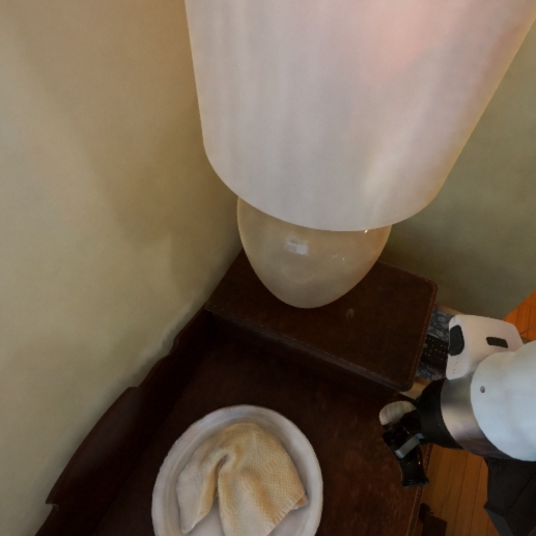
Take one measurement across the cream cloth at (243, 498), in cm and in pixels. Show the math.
Physical span ≈ 16.9 cm
Edges: (195, 451), (273, 528)
Apparent span = √((273 - 195)² + (528 - 451)²) = 110 px
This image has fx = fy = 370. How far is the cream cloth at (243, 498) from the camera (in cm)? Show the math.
Distance from the camera = focal length · physical span / apparent span = 370 · 16.9 / 110 = 56.8 cm
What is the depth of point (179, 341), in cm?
61.4
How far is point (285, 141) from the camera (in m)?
0.290
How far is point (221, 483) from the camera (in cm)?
54.7
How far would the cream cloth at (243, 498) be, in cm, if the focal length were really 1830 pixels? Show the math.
Distance from the camera = focal length · physical span / apparent span = 1830 · 16.9 / 110 = 281.2 cm
